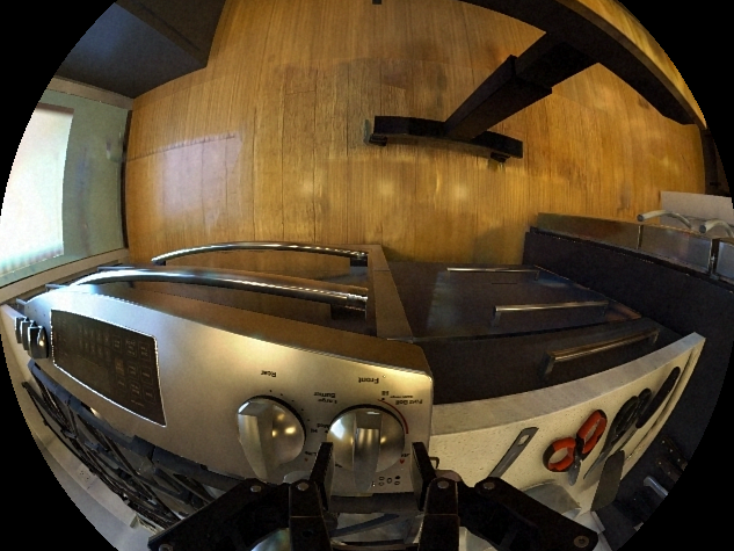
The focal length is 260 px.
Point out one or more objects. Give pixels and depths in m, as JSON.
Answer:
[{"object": "cabinet drawer", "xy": [406, 269], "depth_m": 0.827}, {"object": "black stove grate", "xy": [139, 448], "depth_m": 0.151}, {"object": "red handled shears", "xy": [582, 451], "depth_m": 0.178}, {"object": "range knob", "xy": [356, 447], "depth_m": 0.122}, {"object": "oven door", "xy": [354, 254], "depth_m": 0.583}, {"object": "black scissors", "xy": [618, 418], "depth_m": 0.176}]

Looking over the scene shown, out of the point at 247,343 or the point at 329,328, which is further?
the point at 329,328

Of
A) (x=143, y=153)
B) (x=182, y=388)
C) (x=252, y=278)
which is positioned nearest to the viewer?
(x=182, y=388)

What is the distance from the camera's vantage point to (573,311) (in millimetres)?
451

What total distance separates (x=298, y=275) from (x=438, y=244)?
70.3cm

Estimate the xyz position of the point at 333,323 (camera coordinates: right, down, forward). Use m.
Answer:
(-0.039, 0.055, 0.289)

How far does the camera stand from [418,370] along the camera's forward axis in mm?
162

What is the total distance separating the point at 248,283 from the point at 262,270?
0.977 ft

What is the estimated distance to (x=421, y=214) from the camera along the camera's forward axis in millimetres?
1013

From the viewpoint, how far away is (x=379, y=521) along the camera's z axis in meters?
0.15

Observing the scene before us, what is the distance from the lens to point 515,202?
3.244 feet

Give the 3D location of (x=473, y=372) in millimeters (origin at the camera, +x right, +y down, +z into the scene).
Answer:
(134, 122, 287)

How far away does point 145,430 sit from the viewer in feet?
0.50

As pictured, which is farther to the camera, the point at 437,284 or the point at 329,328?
the point at 437,284

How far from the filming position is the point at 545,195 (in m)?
0.97

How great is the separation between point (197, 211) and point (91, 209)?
67.7cm

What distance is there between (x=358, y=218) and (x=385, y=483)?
953mm

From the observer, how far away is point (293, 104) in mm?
893
